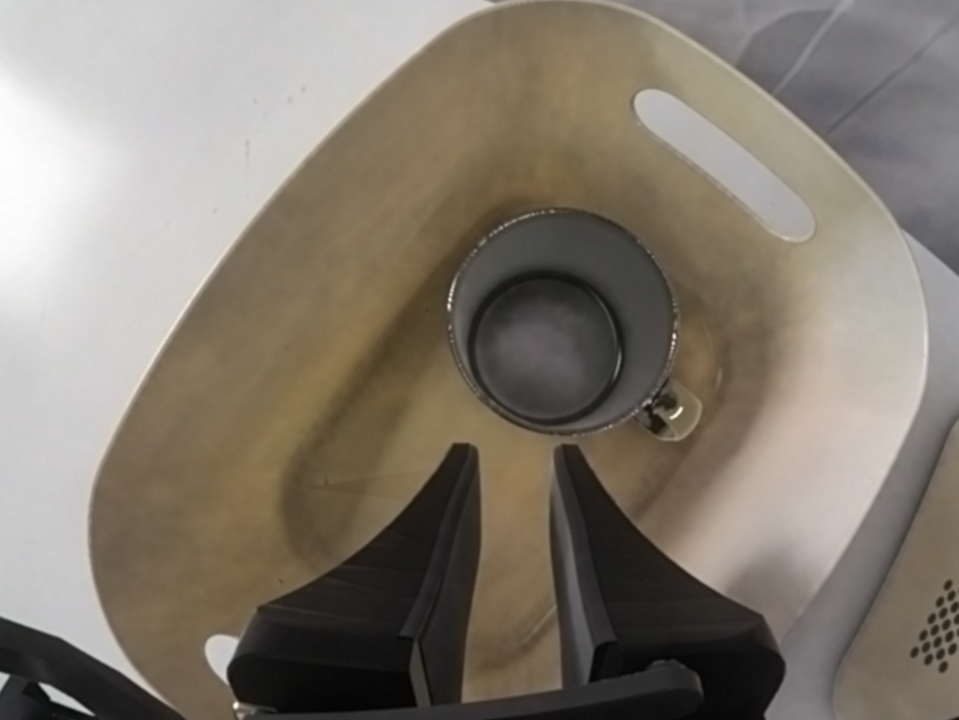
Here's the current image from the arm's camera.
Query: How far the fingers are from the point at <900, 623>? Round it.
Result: Estimated at 10 inches.
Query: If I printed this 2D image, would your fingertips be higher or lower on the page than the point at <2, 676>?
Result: In the 2D image, the fingertips appear higher than the point at <2, 676>.
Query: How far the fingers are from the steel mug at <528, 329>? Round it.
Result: Estimated at 6 inches.
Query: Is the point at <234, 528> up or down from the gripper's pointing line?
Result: For pointing at the point at <234, 528>, the required vertical shift in the tool frame is down.
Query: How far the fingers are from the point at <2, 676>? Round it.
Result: Estimated at 17 inches.
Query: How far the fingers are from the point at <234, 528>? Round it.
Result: Estimated at 6 inches.
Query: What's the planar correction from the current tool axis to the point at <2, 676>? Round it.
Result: Move the gripper 15 inches to the left and 9 inches down.
